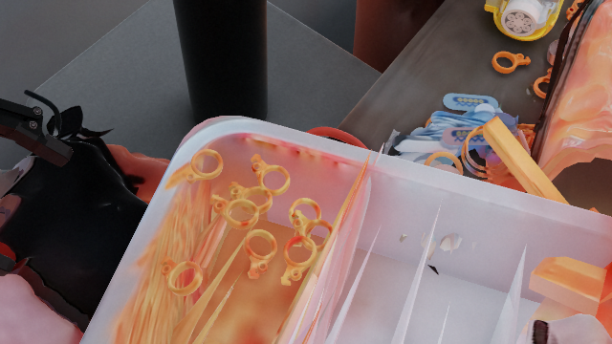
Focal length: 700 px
Query: closer to camera: the spot at (177, 110) or the spot at (573, 99)?
Result: The spot at (573, 99).
Query: The spot at (226, 150) is how far from the orange plastic ring at (518, 58)? Report lengths in centimeters. Round it. Don't use digits.
Result: Thirty-two centimetres.
Query: Can you tell how far the orange plastic ring at (518, 58) is from the camera? Report lengths in centimeters. Round it. Don't use digits.
Result: Sixty-nine centimetres.
